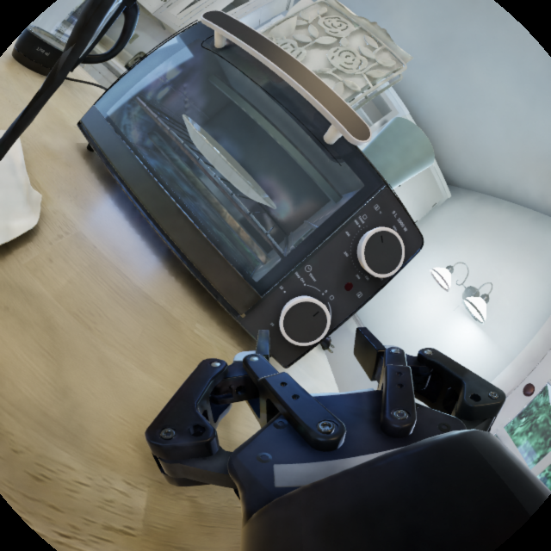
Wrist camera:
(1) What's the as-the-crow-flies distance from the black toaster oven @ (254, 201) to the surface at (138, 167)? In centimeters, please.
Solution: Approx. 11.6 cm.
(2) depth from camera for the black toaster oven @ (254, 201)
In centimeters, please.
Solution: Approx. 19.4 cm.
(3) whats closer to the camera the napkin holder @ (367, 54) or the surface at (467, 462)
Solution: The surface at (467, 462).
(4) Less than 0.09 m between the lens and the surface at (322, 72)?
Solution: Nope.
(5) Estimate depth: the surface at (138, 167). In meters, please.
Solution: Approx. 0.183 m.
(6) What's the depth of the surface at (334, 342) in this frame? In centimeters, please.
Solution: Approx. 178.7 cm.
